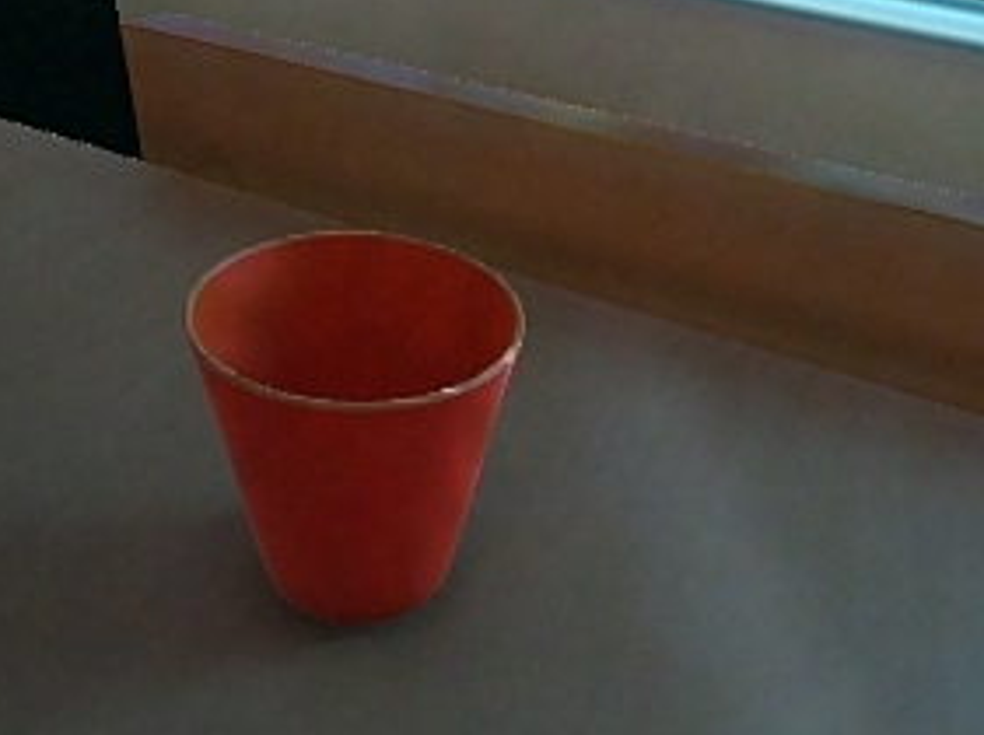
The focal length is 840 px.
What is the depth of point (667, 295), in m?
0.376
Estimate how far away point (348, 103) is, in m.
0.385
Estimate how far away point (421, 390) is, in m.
0.238
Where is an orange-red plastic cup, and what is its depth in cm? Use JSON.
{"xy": [372, 470], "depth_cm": 17.7}
